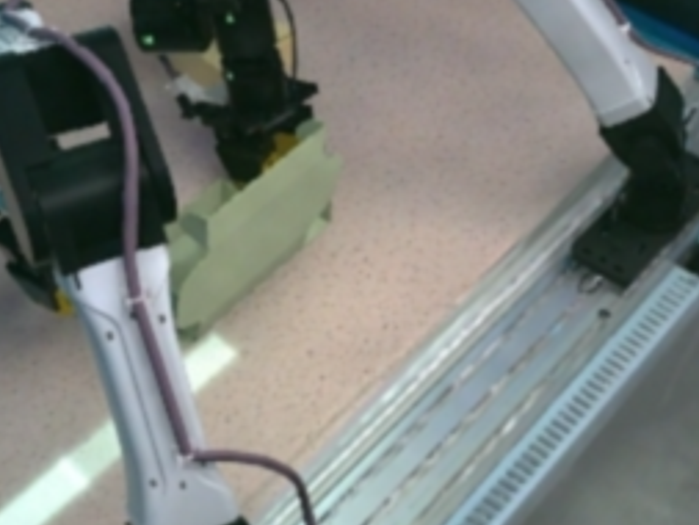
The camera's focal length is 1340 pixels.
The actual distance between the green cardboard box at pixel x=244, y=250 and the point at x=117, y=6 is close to 514 millimetres.
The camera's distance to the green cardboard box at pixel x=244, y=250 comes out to 1163 millimetres.
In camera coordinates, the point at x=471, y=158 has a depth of 1387 millimetres.
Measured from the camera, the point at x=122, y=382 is 841 millimetres away.
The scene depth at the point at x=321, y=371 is 1195 millimetres.
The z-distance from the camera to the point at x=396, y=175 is 1369 millimetres.
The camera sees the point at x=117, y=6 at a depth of 1556 millimetres.
